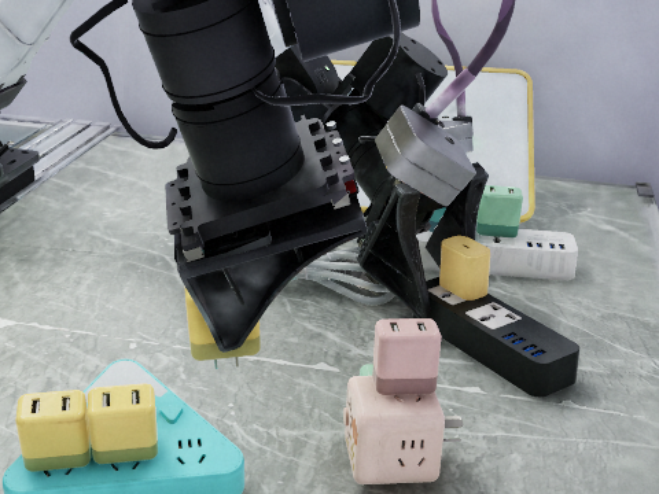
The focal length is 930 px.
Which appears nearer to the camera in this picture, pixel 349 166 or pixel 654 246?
pixel 349 166

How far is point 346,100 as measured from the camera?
42.7cm

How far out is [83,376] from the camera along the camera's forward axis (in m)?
0.73

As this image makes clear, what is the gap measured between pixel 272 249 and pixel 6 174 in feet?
2.22

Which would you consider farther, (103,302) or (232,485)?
(103,302)

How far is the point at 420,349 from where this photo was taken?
0.61m

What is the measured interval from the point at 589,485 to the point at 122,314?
42.1 cm

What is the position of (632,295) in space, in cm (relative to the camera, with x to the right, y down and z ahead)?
(28.9, 4.6, 89.6)

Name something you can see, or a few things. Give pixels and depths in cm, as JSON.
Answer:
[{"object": "black power strip", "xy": [481, 325], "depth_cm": 76.7}, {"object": "pink plug", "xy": [393, 360], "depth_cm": 61.0}, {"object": "yellow plug", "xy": [133, 412], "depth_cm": 56.3}, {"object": "yellow-orange plug", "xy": [459, 253], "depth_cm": 79.5}, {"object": "pink cube socket", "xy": [404, 449], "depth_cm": 61.3}, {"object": "white power strip", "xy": [537, 261], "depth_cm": 91.4}]

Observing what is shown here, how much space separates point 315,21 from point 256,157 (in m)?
0.07

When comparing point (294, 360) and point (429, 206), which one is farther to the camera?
point (429, 206)

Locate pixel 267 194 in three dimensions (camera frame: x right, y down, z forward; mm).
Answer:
(-31, -27, 466)

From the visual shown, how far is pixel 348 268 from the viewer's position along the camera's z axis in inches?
33.72

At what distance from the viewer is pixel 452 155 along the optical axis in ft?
1.55

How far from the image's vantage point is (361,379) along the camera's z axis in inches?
25.23

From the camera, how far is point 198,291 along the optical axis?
0.49 m

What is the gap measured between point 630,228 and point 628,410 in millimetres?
370

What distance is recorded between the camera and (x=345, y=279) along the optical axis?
0.86 metres
